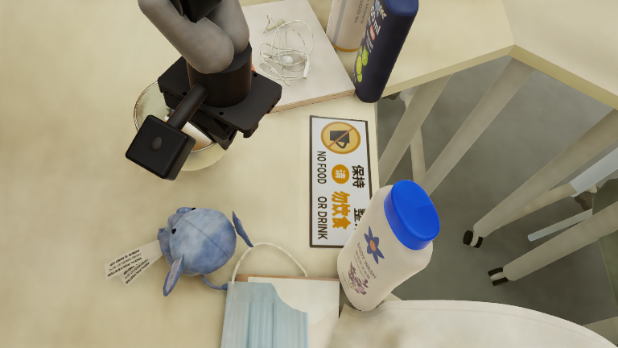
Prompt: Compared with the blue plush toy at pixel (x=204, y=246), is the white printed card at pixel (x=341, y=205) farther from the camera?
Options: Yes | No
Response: Yes

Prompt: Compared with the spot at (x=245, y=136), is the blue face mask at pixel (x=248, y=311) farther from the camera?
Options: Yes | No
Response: Yes

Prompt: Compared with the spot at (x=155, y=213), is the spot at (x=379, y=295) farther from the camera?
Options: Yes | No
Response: No

